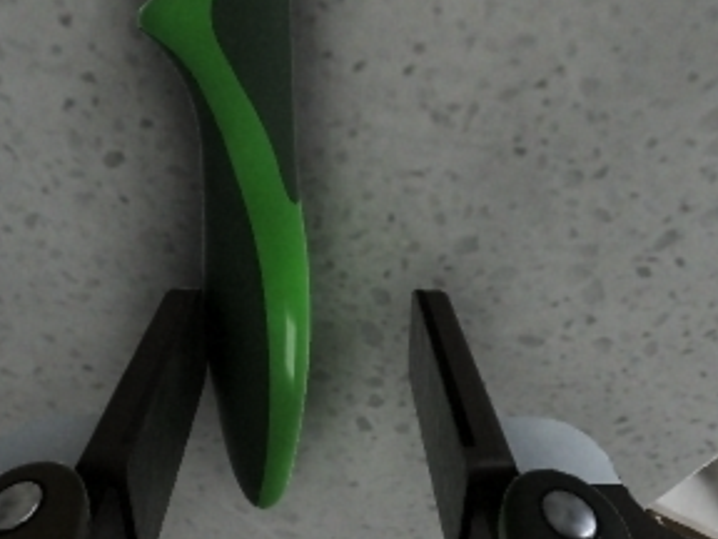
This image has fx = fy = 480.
The picture puts the green knife at [215, 11] at a depth of 0.062 metres.
In camera coordinates, the point at [317, 370] has a depth of 0.115 metres.
From the camera's viewpoint, the farther of the point at [243, 86] and the point at [445, 240] is the point at [445, 240].
The point at [193, 298] lies at roughly 0.084 metres from the camera.
The estimated depth of the point at [676, 198] from the camera is 0.092 metres.
